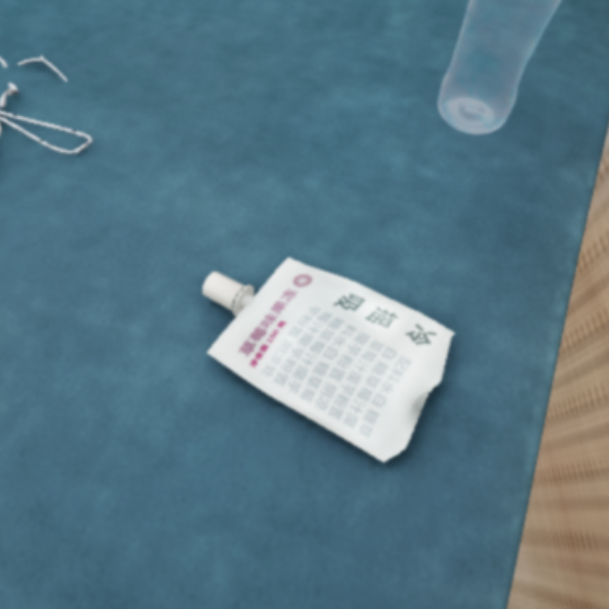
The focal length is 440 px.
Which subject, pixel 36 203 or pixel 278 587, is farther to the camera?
pixel 36 203

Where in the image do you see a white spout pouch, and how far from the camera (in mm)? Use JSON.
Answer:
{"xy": [308, 363], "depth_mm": 226}

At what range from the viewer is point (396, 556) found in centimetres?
20.4

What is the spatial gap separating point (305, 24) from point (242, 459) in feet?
1.200

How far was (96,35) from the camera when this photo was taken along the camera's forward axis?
383mm

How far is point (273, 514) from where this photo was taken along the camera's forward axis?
213mm

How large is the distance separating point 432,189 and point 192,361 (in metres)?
0.199

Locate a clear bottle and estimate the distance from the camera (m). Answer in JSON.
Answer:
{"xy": [520, 7], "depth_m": 0.249}

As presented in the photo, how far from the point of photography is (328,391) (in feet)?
0.727

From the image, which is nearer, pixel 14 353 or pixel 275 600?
pixel 275 600

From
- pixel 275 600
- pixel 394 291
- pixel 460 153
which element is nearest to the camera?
pixel 275 600

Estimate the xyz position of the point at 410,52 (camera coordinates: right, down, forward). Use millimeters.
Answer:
(91, -214, 376)

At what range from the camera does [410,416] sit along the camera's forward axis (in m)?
0.219

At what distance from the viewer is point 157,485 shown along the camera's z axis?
220 millimetres

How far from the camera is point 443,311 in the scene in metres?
0.263

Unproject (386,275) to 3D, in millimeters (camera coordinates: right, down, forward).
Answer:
(53, -18, 275)

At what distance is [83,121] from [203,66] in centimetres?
10.3

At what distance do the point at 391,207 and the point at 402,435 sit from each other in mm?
157

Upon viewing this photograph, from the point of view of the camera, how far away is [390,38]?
15.13 inches
